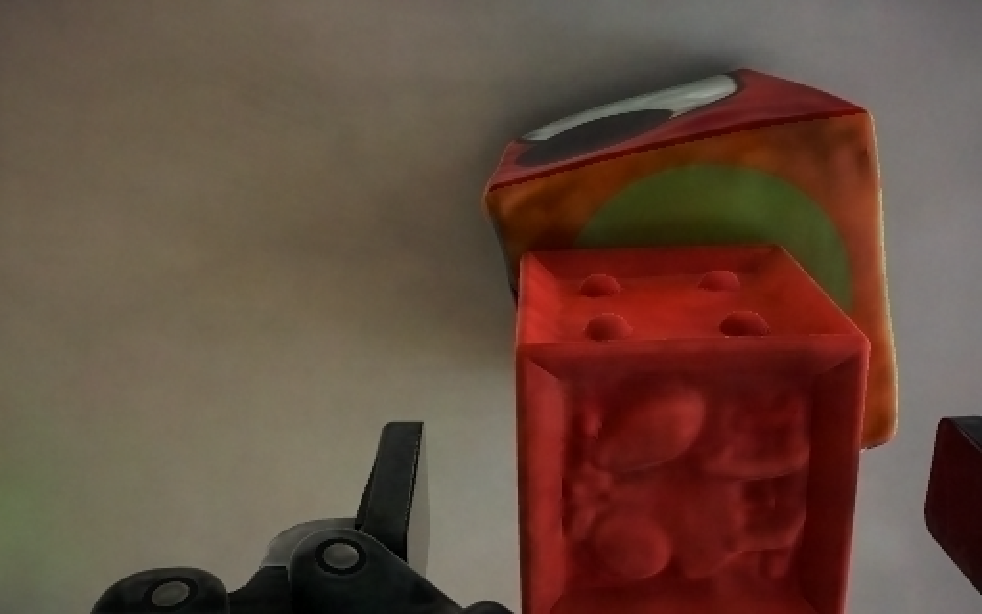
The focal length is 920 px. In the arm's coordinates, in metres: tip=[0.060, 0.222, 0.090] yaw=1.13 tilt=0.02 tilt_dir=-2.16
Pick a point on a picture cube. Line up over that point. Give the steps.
Picture cube: at (706, 171)
Where the gripper would land: (638, 370)
Error right in the image ≈ 0.012 m
Error up in the image ≈ 0.042 m
Image right, in the arm's axes = (cos(yaw), sin(yaw)) = (cos(1.13), sin(1.13)) = (0.427, 0.904)
Image up, in the arm's axes = (-sin(yaw), cos(yaw)) = (-0.904, 0.427)
Move = error right · image right + error up · image up = 0.012 · (0.427, 0.904) + 0.042 · (-0.904, 0.427) = (-0.033, 0.029) m
Goal = tip + move = (0.060, 0.222) + (-0.033, 0.029) = (0.027, 0.251) m
Distance to move = √((-0.033)² + 0.029²) = 0.044 m
Lined up to begin with (within 0.02 m)? 0.044 ≥ 0.02, so no
